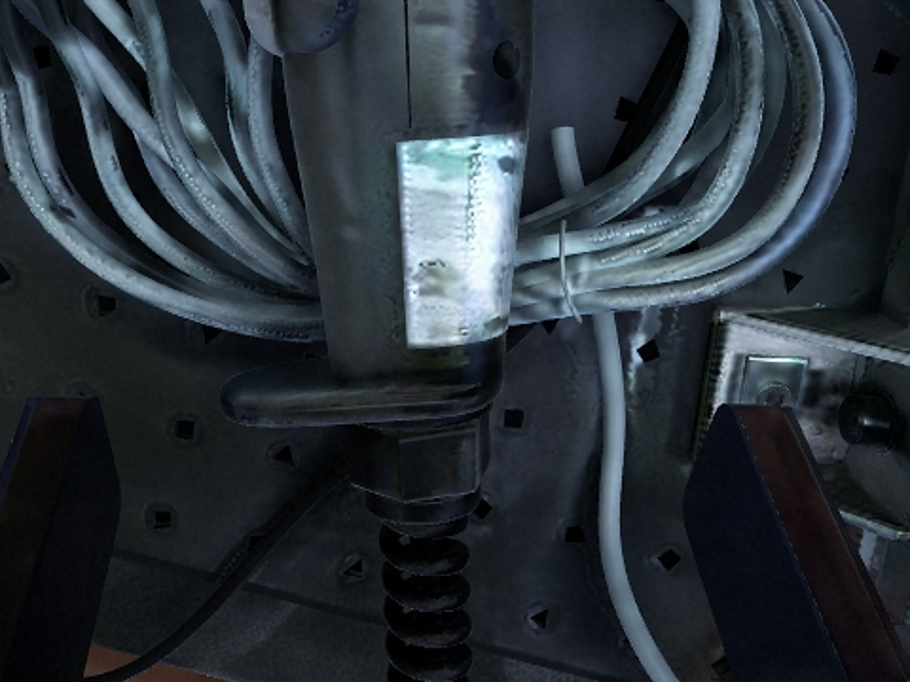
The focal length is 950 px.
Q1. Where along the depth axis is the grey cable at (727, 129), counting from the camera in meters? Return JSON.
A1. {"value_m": 0.194}

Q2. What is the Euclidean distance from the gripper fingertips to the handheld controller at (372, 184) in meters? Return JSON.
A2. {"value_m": 0.055}

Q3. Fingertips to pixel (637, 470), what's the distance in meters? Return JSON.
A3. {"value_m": 0.132}

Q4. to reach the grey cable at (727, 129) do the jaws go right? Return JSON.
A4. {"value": true}

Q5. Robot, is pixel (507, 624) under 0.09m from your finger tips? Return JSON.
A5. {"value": false}

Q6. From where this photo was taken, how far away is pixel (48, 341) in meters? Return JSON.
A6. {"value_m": 0.224}

